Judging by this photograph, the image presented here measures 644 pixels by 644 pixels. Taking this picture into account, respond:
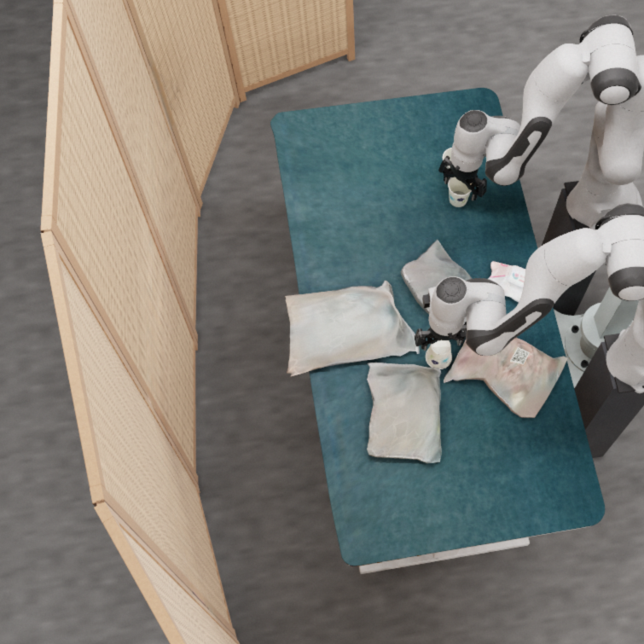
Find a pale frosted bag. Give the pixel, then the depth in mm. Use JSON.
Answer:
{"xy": [334, 333], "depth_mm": 2674}

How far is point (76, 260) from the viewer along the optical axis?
1.89m

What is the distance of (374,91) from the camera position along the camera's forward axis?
3.94 meters

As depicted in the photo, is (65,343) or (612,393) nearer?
(65,343)

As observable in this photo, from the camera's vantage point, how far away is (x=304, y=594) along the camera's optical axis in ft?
10.30

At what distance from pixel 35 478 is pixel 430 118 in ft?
5.71

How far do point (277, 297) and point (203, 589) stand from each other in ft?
4.22

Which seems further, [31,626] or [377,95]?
[377,95]

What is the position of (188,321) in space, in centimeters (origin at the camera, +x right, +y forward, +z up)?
(-44.1, 331.1, 0.2)

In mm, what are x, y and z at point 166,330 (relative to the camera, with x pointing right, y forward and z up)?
(-446, 2890, -25)

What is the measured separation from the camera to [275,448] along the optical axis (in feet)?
10.97

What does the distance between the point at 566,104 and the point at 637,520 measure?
167.7 cm

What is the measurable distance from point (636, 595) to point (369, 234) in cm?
145.4

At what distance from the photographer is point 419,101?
3036 mm

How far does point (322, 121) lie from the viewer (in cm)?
301.4

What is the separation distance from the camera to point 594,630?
3.06m

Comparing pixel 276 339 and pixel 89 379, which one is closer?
pixel 89 379

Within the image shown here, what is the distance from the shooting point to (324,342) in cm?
267.2
